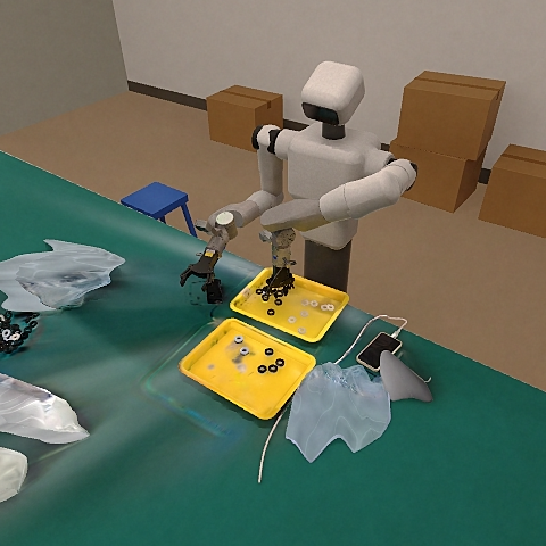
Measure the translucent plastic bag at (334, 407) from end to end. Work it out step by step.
Real size ≈ 28.4 cm
Opposite edges: (289, 419), (389, 395)
Apparent size = √((389 − 289)² + (419 − 395)²) = 103 px
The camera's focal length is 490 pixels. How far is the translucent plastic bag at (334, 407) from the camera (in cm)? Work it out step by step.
Depth = focal length × real size / apparent size = 490 × 28.4 / 103 = 135.1 cm
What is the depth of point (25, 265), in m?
1.648
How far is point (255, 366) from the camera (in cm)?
144.2
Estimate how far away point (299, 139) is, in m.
1.516
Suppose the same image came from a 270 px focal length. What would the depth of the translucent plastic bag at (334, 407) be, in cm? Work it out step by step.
Depth = focal length × real size / apparent size = 270 × 28.4 / 103 = 74.4 cm
